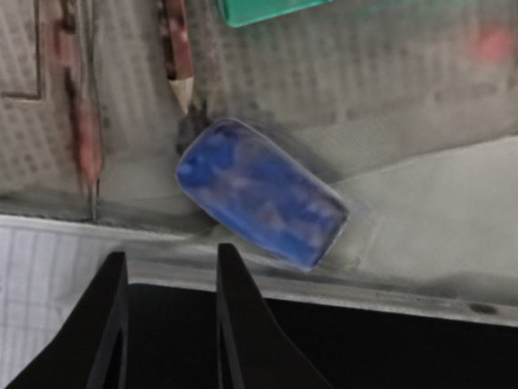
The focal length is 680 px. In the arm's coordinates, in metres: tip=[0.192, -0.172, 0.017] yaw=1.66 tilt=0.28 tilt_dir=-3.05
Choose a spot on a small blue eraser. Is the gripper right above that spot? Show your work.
Small blue eraser: pixel (269, 183)
Spot straight below the gripper: (176, 161)
Offset right in the image ≈ 0.025 m
Offset up in the image ≈ 0.001 m
Image right, in the arm's axes = (cos(yaw), sin(yaw)) = (cos(1.66), sin(1.66)) = (-0.089, 0.996)
Image up, in the arm's axes = (-sin(yaw), cos(yaw)) = (-0.996, -0.089)
Move = offset right × image right + offset up × image up = 0.025 × (-0.089, 0.996) + 0.001 × (-0.996, -0.089) = (-0.003, 0.025) m
Target = tip + move = (0.192, -0.172) + (-0.003, 0.025) = (0.189, -0.147) m
Length of the move = √((-0.003)² + 0.025²) = 0.025 m
Lined up (within 0.02 m)? 0.025 ≥ 0.02, so no
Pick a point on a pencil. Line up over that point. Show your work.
Pencil: pixel (175, 39)
Spot straight below the gripper: (176, 161)
Offset right in the image ≈ 0.000 m
Offset up in the image ≈ 0.037 m
Image right, in the arm's axes = (cos(yaw), sin(yaw)) = (cos(1.66), sin(1.66)) = (-0.089, 0.996)
Image up, in the arm's axes = (-sin(yaw), cos(yaw)) = (-0.996, -0.089)
Move = offset right × image right + offset up × image up = 0.000 × (-0.089, 0.996) + 0.037 × (-0.996, -0.089) = (-0.037, -0.003) m
Target = tip + move = (0.192, -0.172) + (-0.037, -0.003) = (0.155, -0.175) m
Length of the move = √((-0.037)² + (-0.003)²) = 0.037 m
Lined up before moving (within 0.02 m)? 0.037 ≥ 0.02, so no
